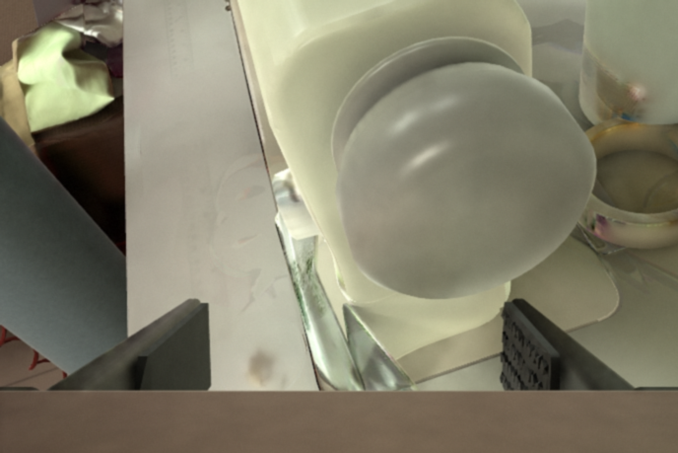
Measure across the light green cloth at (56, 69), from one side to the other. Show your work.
Physical size ~ 15.4 cm
Edges: (18, 83), (94, 56)
Size in pixels = sqrt((94 - 18)**2 + (83 - 56)**2) = 81 px
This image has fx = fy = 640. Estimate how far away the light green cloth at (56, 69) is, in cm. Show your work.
Depth = focal length * physical size / size in pixels = 640 * 15.4 / 81 = 121.7 cm
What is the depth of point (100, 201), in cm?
139.4
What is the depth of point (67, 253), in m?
0.79
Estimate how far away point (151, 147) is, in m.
0.54
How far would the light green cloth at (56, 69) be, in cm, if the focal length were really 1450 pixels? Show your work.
Depth = focal length * physical size / size in pixels = 1450 * 15.4 / 81 = 275.7 cm
